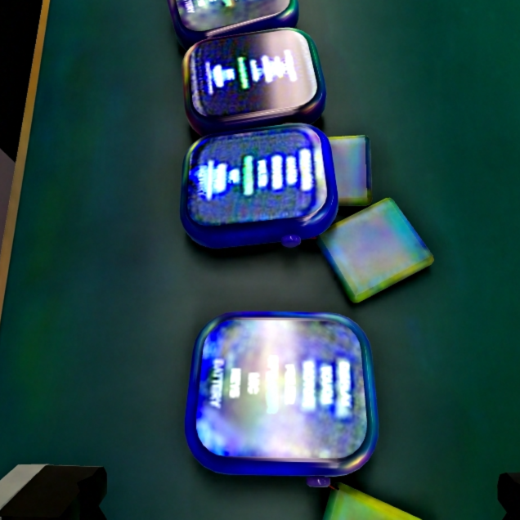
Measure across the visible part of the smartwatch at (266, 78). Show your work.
Physical span ≈ 5.0 cm
Opposite edges: (183, 88), (322, 72)
Apparent span = √((322 − 183)² + (88 − 72)²) = 140 px
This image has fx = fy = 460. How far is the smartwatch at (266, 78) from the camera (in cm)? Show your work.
Depth = focal length × physical span ÷ apparent span = 460 × 5.0 ÷ 140 = 16.4 cm
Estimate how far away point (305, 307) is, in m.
0.145
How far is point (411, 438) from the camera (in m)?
0.130
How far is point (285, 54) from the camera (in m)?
0.166
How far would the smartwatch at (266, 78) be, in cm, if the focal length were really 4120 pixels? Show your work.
Depth = focal length × physical span ÷ apparent span = 4120 × 5.0 ÷ 140 = 147.1 cm
